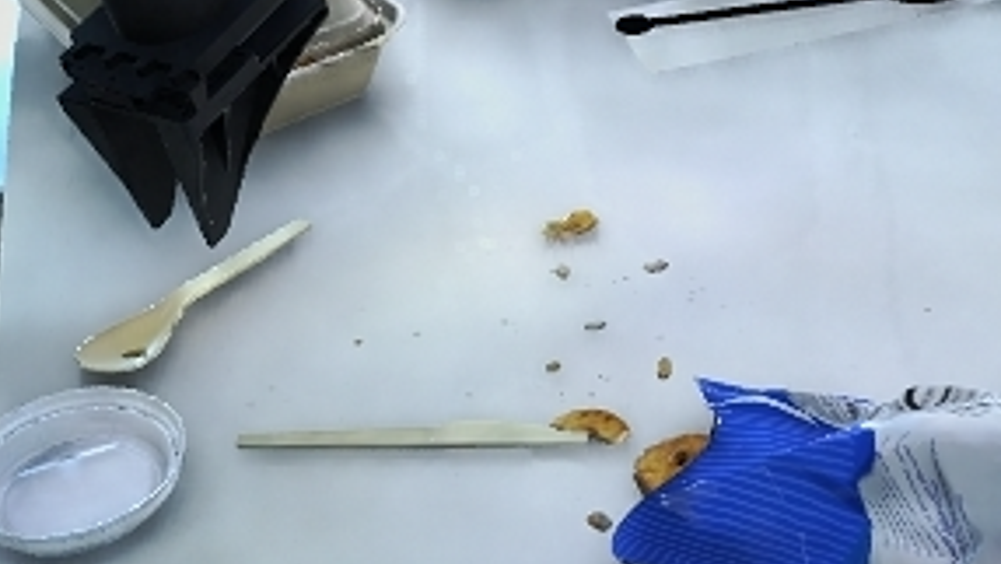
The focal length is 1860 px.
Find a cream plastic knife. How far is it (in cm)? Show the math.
Position in the image: (474, 436)
Endpoints: (273, 434), (576, 434)
Apparent size = 576 - 273 = 303 px
Actual size ≈ 13.0 cm
Distance from the camera = focal length * actual size / apparent size = 1860 * 13.0 / 303 = 79.8 cm
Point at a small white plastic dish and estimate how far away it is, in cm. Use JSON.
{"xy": [15, 467], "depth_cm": 79.1}
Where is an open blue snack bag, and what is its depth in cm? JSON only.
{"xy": [845, 530], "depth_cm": 68.8}
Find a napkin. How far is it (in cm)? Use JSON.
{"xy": [684, 43], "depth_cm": 107.1}
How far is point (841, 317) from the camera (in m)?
0.840
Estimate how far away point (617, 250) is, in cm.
89.9
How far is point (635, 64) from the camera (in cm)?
105.7
